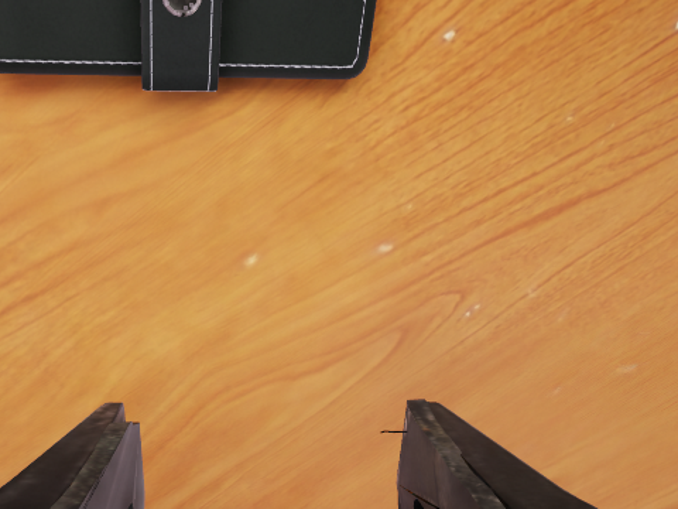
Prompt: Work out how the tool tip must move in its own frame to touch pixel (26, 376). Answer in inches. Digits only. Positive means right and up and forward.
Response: [-3.3, -3.5, 5.5]

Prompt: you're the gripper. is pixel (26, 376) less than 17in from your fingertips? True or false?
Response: true

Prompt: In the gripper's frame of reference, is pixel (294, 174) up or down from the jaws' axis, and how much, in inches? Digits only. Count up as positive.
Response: -0.5

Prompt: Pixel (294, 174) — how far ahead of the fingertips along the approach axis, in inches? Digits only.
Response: 5.7

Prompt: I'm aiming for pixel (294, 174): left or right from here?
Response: right

